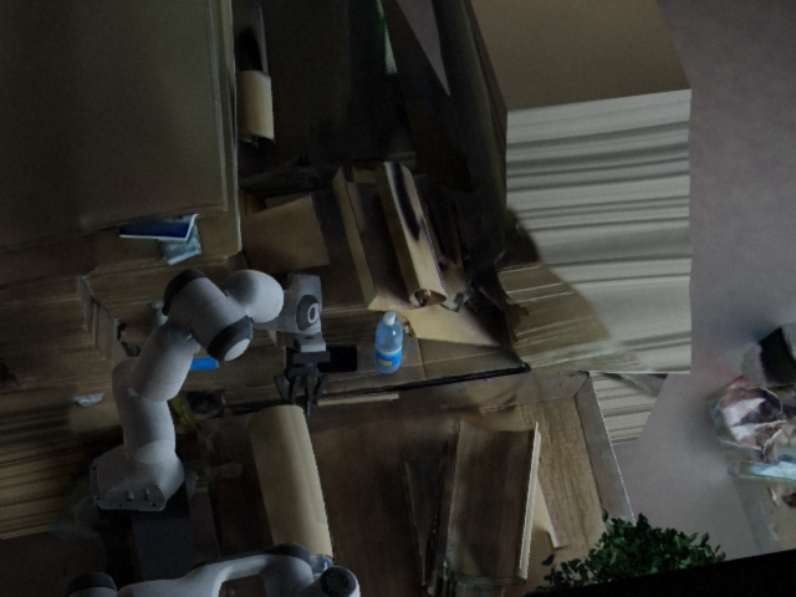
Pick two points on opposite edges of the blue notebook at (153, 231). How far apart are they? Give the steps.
Physical span ≈ 17.2 cm
Edge pixels: (119, 236), (191, 226)
Span in pixels = √((191 − 119)² + (236 − 226)²) = 73 px
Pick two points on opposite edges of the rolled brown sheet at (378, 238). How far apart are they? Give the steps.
Physical span ≈ 19.7 cm
Edge pixels: (349, 247), (425, 225)
Span in pixels = √((425 − 349)² + (247 − 225)²) = 79 px
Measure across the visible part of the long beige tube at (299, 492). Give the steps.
Physical span ≈ 13.9 cm
Edge pixels: (263, 500), (321, 488)
Span in pixels = √((321 − 263)² + (500 − 488)²) = 59 px
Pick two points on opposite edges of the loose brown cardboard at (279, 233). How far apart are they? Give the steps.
Physical span ≈ 16.5 cm
Edge pixels: (271, 207), (290, 270)
Span in pixels = √((290 − 271)² + (270 − 207)²) = 66 px
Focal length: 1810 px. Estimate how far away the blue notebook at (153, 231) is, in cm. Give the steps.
Depth = focal length × physical span / span in pixels = 1810 × 17.2 / 73 = 426.5 cm
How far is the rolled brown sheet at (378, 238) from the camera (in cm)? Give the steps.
Depth = focal length × physical span / span in pixels = 1810 × 19.7 / 79 = 451.4 cm
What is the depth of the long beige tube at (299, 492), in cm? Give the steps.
Depth = focal length × physical span / span in pixels = 1810 × 13.9 / 59 = 426.4 cm
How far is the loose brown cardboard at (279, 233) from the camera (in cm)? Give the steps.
Depth = focal length × physical span / span in pixels = 1810 × 16.5 / 66 = 452.5 cm
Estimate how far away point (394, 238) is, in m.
4.281
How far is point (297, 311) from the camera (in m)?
4.164
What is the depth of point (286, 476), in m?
4.208
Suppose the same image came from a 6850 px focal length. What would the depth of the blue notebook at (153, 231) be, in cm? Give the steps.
Depth = focal length × physical span / span in pixels = 6850 × 17.2 / 73 = 1614.0 cm
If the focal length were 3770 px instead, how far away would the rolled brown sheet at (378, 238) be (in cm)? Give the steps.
Depth = focal length × physical span / span in pixels = 3770 × 19.7 / 79 = 940.1 cm
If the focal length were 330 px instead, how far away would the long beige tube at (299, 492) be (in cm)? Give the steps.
Depth = focal length × physical span / span in pixels = 330 × 13.9 / 59 = 77.7 cm
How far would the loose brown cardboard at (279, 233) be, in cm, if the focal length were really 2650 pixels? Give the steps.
Depth = focal length × physical span / span in pixels = 2650 × 16.5 / 66 = 662.5 cm
